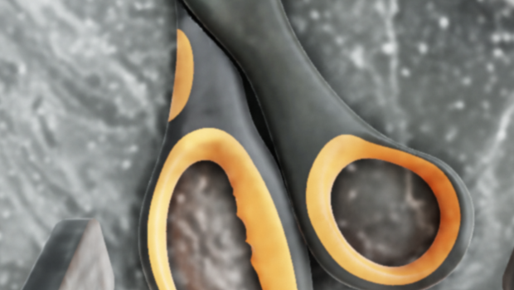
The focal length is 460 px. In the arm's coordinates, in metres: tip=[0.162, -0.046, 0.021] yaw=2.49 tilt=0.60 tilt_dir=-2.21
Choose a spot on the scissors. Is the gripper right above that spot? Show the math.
Scissors: at (235, 10)
Spot straight below the gripper: (303, 204)
Error right in the picture ≈ -0.017 m
Error up in the picture ≈ 0.046 m
Picture right, in the arm's axes = (cos(yaw), sin(yaw)) = (cos(2.49), sin(2.49)) = (-0.795, 0.606)
Picture up, in the arm's axes = (-sin(yaw), cos(yaw)) = (-0.606, -0.795)
Move = error right × picture right + error up × picture up = -0.017 × (-0.795, 0.606) + 0.046 × (-0.606, -0.795) = (-0.014, -0.047) m
New position = tip + move = (0.162, -0.046) + (-0.014, -0.047) = (0.148, -0.093) m
Length of the move = √((-0.014)² + (-0.047)²) = 0.049 m
Lined up (within 0.02 m)? 0.049 ≥ 0.02, so no
